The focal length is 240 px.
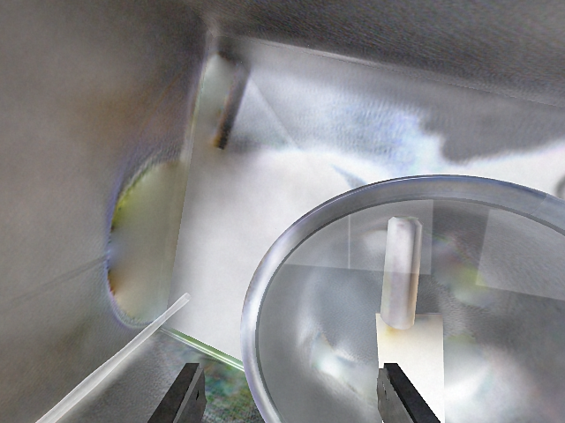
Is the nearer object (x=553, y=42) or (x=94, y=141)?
(x=553, y=42)

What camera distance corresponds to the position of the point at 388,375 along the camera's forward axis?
75mm

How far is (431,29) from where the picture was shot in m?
0.16

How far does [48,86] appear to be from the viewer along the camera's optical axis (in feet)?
0.48

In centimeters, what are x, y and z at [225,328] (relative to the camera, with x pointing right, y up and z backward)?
(-7.8, -16.1, -32.8)

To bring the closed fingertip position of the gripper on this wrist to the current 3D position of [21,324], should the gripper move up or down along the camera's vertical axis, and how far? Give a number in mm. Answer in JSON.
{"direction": "down", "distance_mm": 26}

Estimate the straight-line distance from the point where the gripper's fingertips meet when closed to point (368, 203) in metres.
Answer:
0.13

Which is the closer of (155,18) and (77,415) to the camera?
(155,18)

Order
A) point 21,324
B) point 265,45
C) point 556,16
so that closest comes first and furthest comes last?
point 556,16, point 21,324, point 265,45

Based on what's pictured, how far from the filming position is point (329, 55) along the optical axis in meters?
0.22

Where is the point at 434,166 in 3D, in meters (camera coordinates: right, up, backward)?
(0.147, 0.043, -0.227)

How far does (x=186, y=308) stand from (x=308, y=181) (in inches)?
9.78

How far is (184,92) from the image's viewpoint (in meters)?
0.26

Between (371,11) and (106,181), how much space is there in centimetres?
24.1

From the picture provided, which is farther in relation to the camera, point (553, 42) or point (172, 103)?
point (172, 103)

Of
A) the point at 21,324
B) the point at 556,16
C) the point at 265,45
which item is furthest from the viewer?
the point at 265,45

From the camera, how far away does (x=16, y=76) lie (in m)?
0.13

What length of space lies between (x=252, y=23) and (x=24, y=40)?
0.17 metres

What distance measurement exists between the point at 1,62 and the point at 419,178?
25.3 centimetres

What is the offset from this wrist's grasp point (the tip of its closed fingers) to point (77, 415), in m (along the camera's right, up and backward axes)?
(-0.207, -0.144, -0.159)

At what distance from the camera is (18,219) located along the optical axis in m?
0.16

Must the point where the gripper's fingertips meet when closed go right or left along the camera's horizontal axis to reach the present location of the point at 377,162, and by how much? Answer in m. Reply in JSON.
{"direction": "right", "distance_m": 0.094}

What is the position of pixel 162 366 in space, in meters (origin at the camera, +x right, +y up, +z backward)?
(-0.152, -0.198, -0.305)

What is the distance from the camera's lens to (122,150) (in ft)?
0.69

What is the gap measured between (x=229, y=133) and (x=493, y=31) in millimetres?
228

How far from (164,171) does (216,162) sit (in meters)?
0.06

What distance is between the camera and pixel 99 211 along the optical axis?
20.7 cm
